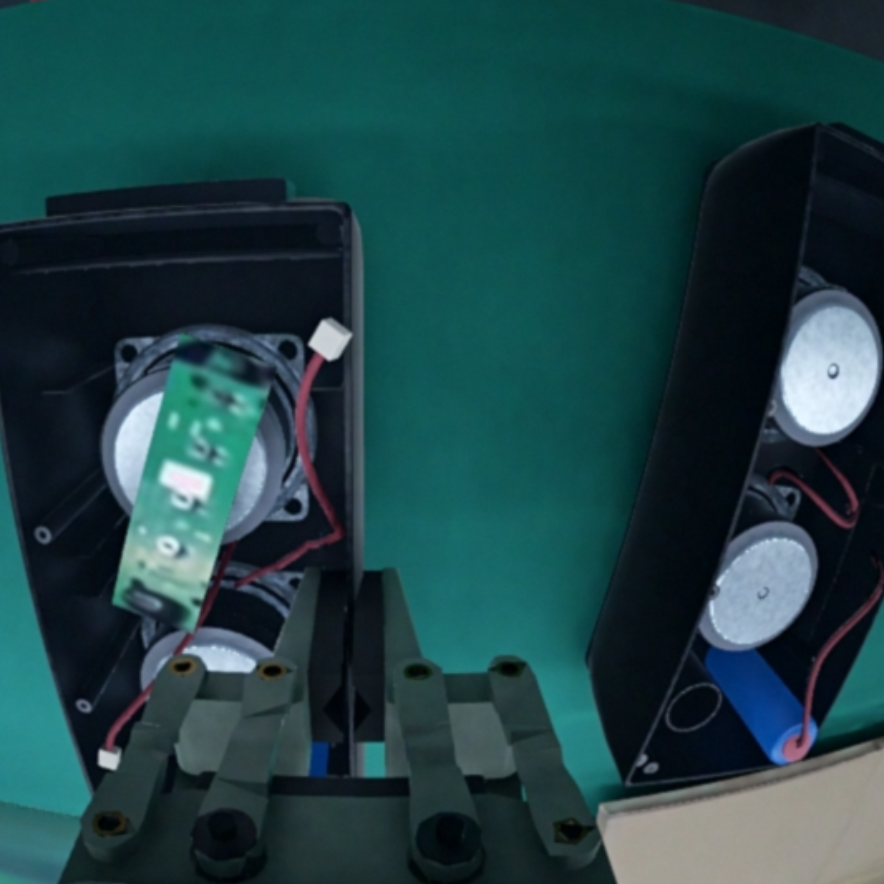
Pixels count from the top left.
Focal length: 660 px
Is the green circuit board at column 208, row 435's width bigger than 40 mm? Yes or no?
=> no
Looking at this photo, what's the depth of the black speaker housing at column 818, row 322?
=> 176 mm
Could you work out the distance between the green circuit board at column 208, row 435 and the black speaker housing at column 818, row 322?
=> 188 mm
